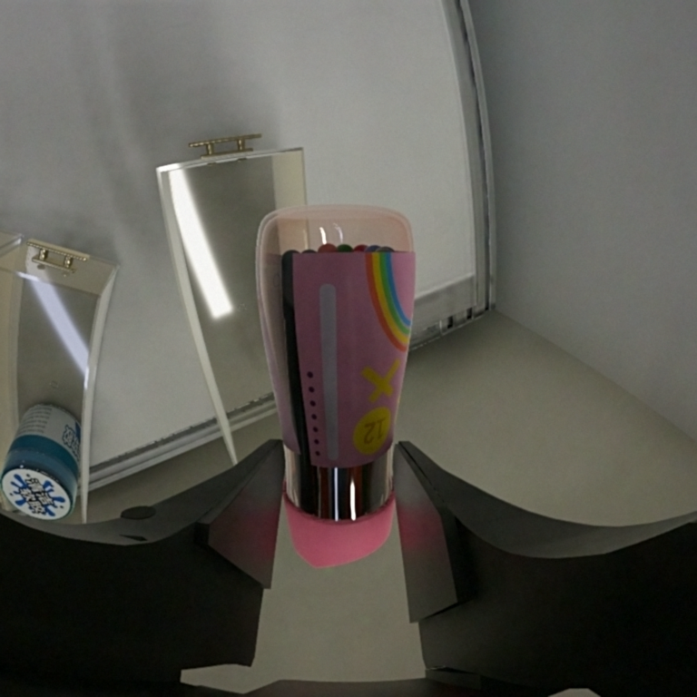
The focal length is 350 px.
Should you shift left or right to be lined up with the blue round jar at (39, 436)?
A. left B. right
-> A
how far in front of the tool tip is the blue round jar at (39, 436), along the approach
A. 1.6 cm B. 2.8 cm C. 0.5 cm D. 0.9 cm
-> B
